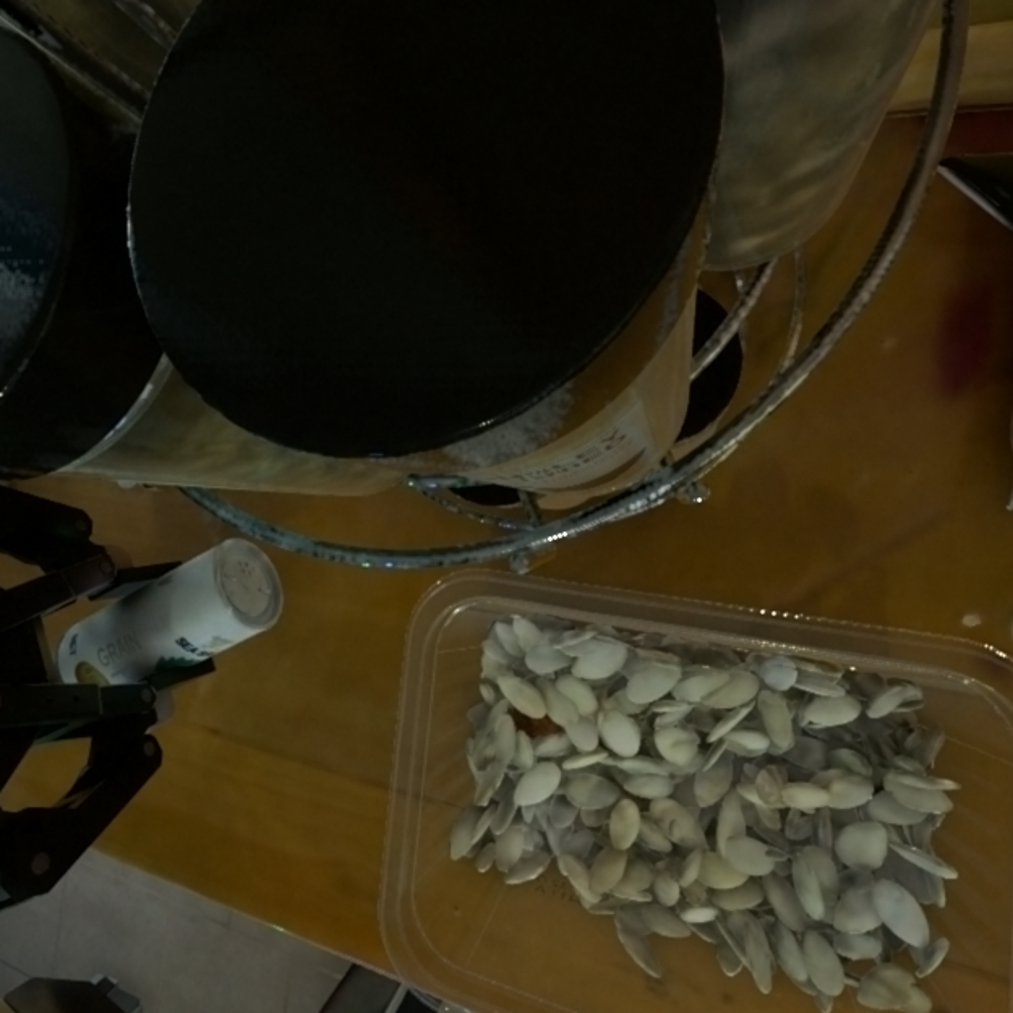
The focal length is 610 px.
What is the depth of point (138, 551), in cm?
34.5
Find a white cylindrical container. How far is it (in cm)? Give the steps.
Pixel: (115, 637)
Edges: (146, 585), (187, 666)
Size in the image = √((187 - 146)² + (666 - 585)²) = 91 px
Actual size ≈ 3.8 cm
Distance = focal length × actual size / size in the image = 610 × 3.8 / 91 = 25.5 cm
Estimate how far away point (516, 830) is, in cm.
23.8
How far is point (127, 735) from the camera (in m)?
0.227
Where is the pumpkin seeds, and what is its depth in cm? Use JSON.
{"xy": [490, 790], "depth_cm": 22.0}
